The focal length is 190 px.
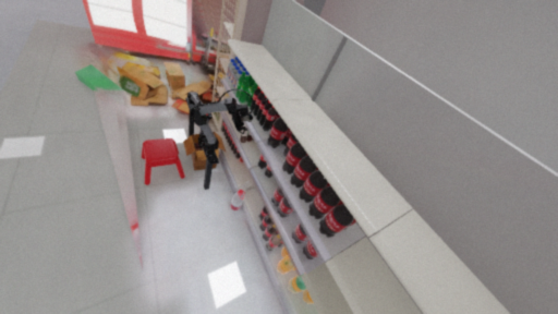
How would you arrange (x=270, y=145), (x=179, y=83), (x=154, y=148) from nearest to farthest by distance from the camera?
(x=270, y=145), (x=154, y=148), (x=179, y=83)

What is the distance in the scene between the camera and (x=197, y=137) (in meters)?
2.01

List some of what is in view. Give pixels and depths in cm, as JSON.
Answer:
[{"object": "green carton", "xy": [105, 84], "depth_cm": 227.0}, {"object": "long pale strip", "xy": [108, 110], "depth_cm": 208.3}, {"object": "red plastic stool", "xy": [167, 152], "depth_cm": 173.4}]

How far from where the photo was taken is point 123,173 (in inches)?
66.72

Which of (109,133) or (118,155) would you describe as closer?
(118,155)

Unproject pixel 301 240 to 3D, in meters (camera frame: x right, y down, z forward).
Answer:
(0.147, 0.549, 1.240)

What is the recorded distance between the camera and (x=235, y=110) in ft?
4.16

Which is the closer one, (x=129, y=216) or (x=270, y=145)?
(x=270, y=145)

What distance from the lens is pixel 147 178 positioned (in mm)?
1697

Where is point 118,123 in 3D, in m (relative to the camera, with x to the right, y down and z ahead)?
(-1.692, -0.350, 1.980)

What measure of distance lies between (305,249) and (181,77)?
2840 mm

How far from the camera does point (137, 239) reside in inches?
55.57

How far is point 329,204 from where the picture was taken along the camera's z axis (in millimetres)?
974

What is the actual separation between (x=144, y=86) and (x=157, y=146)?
124.0 centimetres

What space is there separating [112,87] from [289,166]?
249.6cm

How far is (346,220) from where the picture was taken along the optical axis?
90.6 cm

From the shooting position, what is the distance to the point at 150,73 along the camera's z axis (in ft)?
8.52

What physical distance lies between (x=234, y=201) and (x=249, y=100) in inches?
35.77
